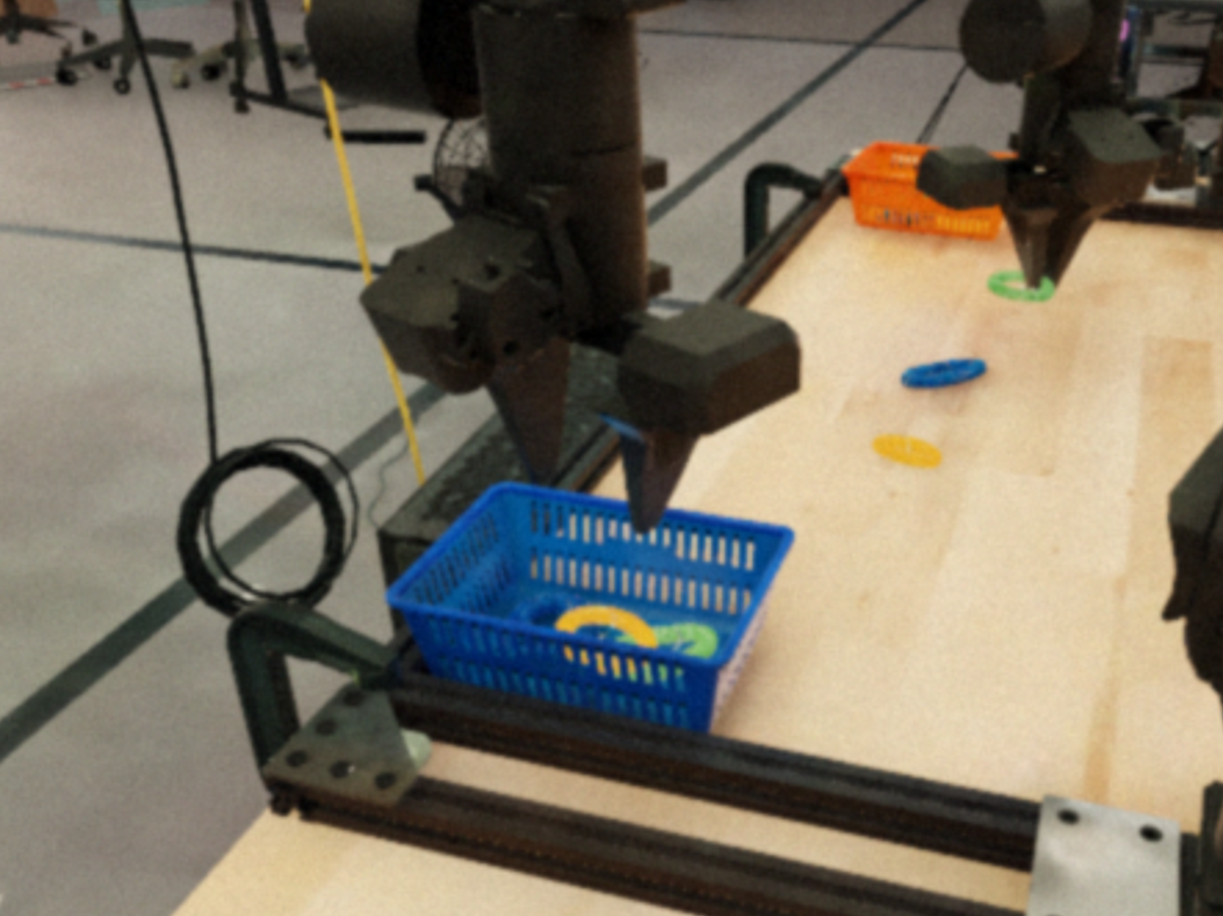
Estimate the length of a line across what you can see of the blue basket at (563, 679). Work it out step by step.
Physical span ≈ 15.7 cm
Opposite edges: (417, 561), (760, 632)
Span in the image = √((760 − 417)² + (632 − 561)²) = 350 px
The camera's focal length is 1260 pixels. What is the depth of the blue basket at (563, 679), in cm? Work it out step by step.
Distance from the camera = focal length × physical span ÷ span in the image = 1260 × 15.7 ÷ 350 = 56.5 cm
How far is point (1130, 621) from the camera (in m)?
0.625
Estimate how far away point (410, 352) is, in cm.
44.2
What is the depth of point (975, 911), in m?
0.439
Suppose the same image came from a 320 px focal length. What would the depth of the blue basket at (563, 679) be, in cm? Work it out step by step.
Distance from the camera = focal length × physical span ÷ span in the image = 320 × 15.7 ÷ 350 = 14.4 cm
